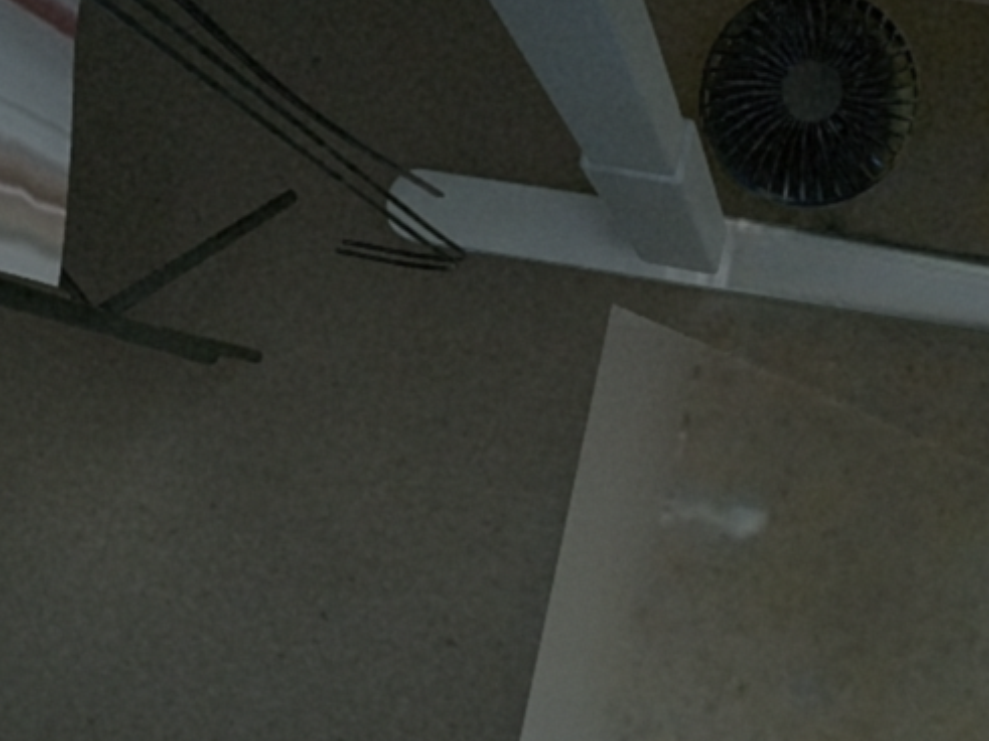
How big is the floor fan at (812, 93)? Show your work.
Physical size ≈ 20.9 cm
Edge pixels: (729, 177), (890, 16)
Size in the image = √((890 - 729)² + (177 - 16)²) = 228 px
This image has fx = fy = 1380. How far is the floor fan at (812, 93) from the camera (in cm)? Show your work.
Depth = focal length × physical size / size in the image = 1380 × 20.9 / 228 = 126.5 cm
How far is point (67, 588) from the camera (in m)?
1.520
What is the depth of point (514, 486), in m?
1.429
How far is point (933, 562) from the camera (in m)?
1.349
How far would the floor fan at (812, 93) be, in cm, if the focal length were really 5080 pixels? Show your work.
Depth = focal length × physical size / size in the image = 5080 × 20.9 / 228 = 465.7 cm
